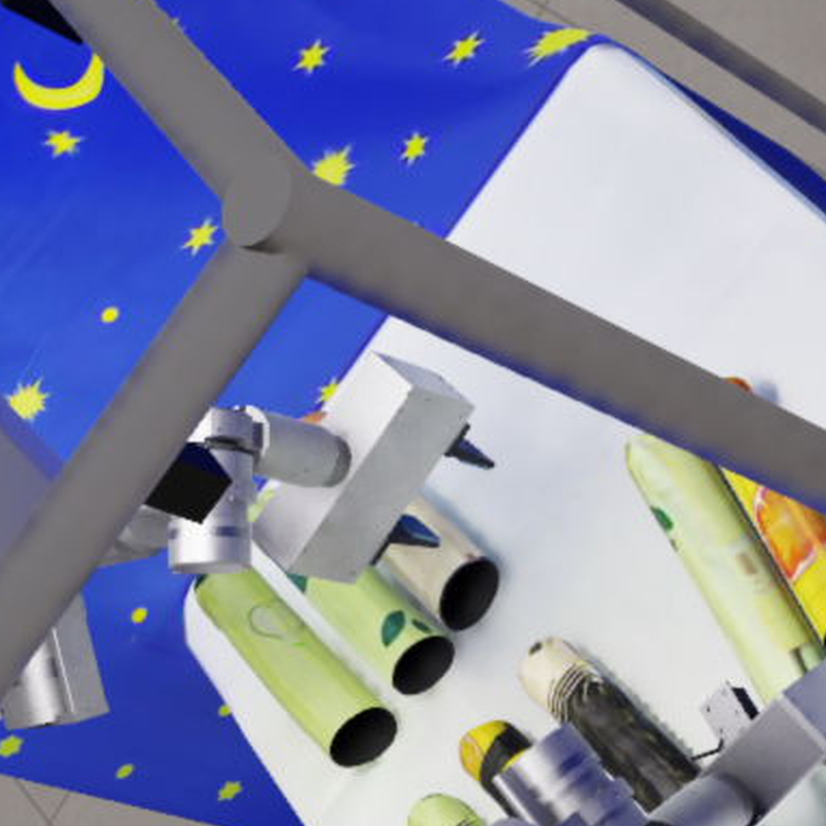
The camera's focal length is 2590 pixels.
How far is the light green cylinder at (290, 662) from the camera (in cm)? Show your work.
Actual span: about 5.6 cm
Endpoints: (265, 687), (318, 636)
Span in the image = sqrt((318 - 265)^2 + (687 - 636)^2) = 74 px
Distance = focal length * actual span / span in the image = 2590 * 5.6 / 74 = 196.0 cm
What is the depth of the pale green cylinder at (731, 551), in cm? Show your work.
Actual span: about 5.1 cm
Endpoints: (690, 576), (756, 537)
Span in the image = sqrt((756 - 690)^2 + (576 - 537)^2) = 77 px
Distance = focal length * actual span / span in the image = 2590 * 5.1 / 77 = 171.5 cm
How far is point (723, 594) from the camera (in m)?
1.69
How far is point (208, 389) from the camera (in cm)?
58.5
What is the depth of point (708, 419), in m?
0.68
